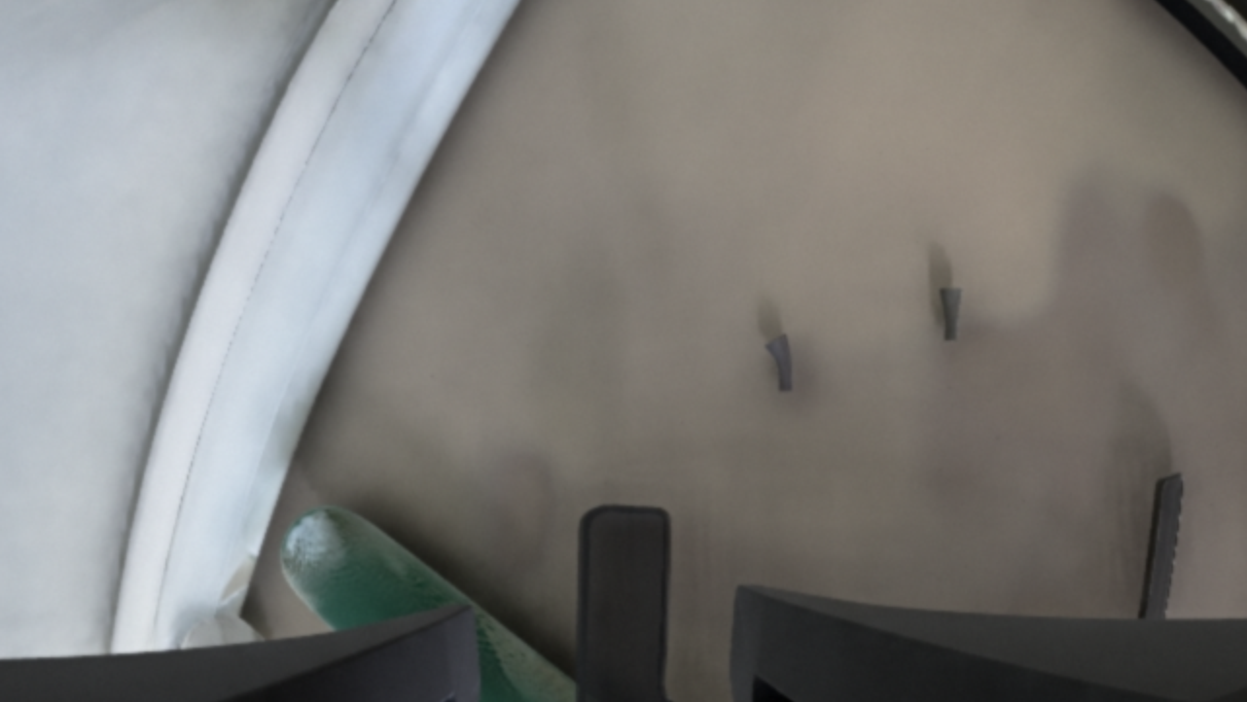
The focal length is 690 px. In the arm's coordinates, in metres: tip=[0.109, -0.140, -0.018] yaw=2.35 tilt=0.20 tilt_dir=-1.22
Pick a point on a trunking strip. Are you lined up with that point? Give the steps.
Trunking strip: at (148, 537)
Where the gripper would land: (620, 601)
Gap right in the picture: about -0.115 m
Gap up in the picture: about -0.006 m (as if seen from straight overhead; perspective puts the point's pixel above the landing spot)
Picture right, in the arm's axes = (cos(yaw), sin(yaw)) = (cos(2.35), sin(2.35)) = (-0.703, 0.711)
Picture up, in the arm's axes = (-sin(yaw), cos(yaw)) = (-0.711, -0.703)
Move = gap right * picture right + gap up * picture up = -0.115 * (-0.703, 0.711) + (-0.006) * (-0.711, -0.703) = (0.085, -0.078) m
New position = tip + move = (0.109, -0.140) + (0.085, -0.078) = (0.194, -0.218) m
Distance to move = sqrt(0.085^2 + (-0.078)^2) = 0.115 m
Lined up (within 0.02 m)? 0.115 >= 0.02, so no
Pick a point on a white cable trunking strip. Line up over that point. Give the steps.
White cable trunking strip: at (360, 160)
Where the gripper would land: (620, 601)
Gap right in the picture: about -0.050 m
Gap up in the picture: about 0.073 m
Picture right, in the arm's axes = (cos(yaw), sin(yaw)) = (cos(2.35), sin(2.35)) = (-0.703, 0.711)
Picture up, in the arm's axes = (-sin(yaw), cos(yaw)) = (-0.711, -0.703)
Move = gap right * picture right + gap up * picture up = -0.050 * (-0.703, 0.711) + 0.073 * (-0.711, -0.703) = (-0.017, -0.087) m
New position = tip + move = (0.109, -0.140) + (-0.017, -0.087) = (0.092, -0.227) m
Distance to move = sqrt((-0.017)^2 + (-0.087)^2) = 0.089 m
Lined up to begin with (within 0.02 m)? 0.089 >= 0.02, so no
